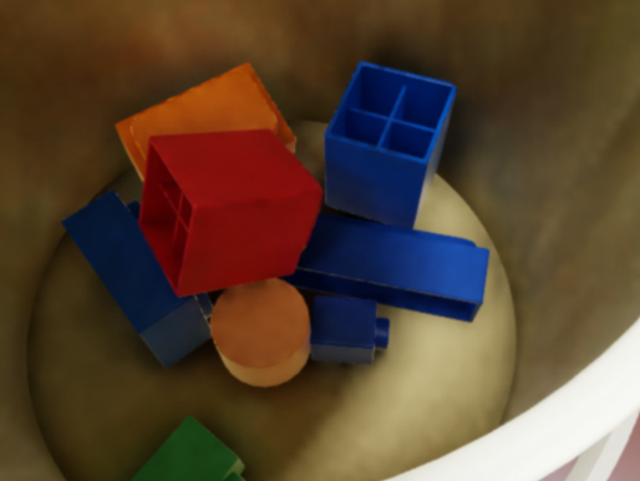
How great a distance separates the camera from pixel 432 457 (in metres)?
0.180

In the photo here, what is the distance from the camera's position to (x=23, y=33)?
0.561 feet

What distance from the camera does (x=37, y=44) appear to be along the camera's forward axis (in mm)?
177

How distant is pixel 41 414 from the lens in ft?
0.614

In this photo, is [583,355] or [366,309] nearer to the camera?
[583,355]

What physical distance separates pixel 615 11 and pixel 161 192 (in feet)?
0.389

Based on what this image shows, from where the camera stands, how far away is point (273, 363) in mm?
170

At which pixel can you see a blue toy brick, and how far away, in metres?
(389, 160), 0.184 metres

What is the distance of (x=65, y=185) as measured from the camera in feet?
0.697

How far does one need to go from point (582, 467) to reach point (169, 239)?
120mm

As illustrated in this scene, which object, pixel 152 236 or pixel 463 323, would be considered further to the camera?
pixel 463 323

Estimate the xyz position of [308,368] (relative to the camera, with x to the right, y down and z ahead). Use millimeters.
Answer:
(-4, 40, 194)

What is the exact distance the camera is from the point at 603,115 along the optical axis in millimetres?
138

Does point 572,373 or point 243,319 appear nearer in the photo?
point 572,373

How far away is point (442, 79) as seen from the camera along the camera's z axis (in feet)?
0.642

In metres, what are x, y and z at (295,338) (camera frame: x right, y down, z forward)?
(-0.007, 0.028, 0.174)

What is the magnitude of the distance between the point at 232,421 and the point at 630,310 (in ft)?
0.408

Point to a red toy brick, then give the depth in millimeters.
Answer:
(229, 213), 154 millimeters

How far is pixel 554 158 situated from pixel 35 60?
147 millimetres
